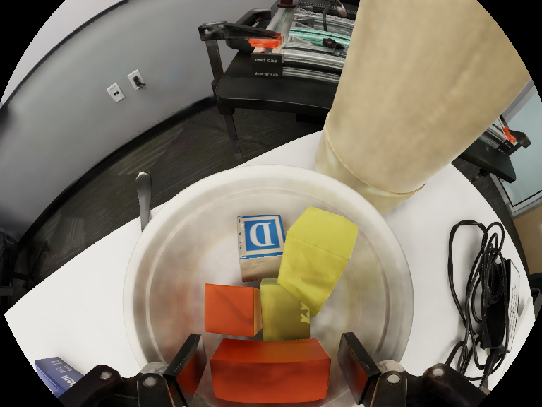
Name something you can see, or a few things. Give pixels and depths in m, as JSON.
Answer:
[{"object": "yellow block", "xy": [306, 239], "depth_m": 0.084}, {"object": "long red block", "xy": [279, 372], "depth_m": 0.072}, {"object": "metal utensil", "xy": [145, 184], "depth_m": 0.174}, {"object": "orange block", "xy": [241, 304], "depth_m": 0.098}]

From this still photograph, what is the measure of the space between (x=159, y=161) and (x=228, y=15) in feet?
3.186

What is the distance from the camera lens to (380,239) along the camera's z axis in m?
0.092

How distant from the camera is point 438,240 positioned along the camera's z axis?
0.487 ft

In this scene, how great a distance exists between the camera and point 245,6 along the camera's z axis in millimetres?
721

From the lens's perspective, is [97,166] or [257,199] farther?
[97,166]

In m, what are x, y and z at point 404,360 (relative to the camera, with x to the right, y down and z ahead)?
(0.119, 0.139, 0.109)

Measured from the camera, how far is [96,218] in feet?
3.169

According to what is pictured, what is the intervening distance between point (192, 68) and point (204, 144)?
495 mm

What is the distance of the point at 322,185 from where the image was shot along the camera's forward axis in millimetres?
100

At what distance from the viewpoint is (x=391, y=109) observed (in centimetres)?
6.8

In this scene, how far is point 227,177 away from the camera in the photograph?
10.3 cm

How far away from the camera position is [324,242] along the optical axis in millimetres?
83

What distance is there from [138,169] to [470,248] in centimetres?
146.7

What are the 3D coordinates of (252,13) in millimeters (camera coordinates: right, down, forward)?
(-37, -378, 269)

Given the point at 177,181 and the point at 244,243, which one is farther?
the point at 177,181

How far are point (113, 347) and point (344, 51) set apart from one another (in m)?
0.414
